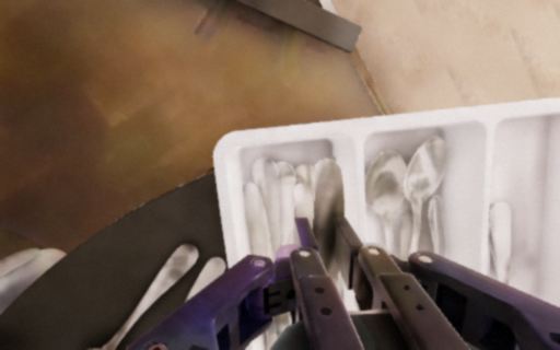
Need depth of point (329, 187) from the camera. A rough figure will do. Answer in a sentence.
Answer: Point (329, 187) sits 15 centimeters from the camera.
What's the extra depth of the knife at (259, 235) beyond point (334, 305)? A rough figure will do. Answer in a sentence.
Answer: From the camera, the knife at (259, 235) is more distant than point (334, 305) by 16 centimeters.
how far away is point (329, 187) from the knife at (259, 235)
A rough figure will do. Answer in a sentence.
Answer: The distance separating the knife at (259, 235) and point (329, 187) is roughly 11 centimeters.
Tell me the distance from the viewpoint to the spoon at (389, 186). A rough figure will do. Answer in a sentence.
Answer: The z-distance from the camera to the spoon at (389, 186) is 25 centimeters.
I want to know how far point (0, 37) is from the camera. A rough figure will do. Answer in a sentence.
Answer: Point (0, 37) appears at a camera distance of 88 centimeters.
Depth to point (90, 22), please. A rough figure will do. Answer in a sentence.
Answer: Point (90, 22) lies at roughly 88 centimeters from the camera.
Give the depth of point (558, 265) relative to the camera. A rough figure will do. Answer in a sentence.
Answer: Along the camera's viewing axis, point (558, 265) is 26 centimeters out.
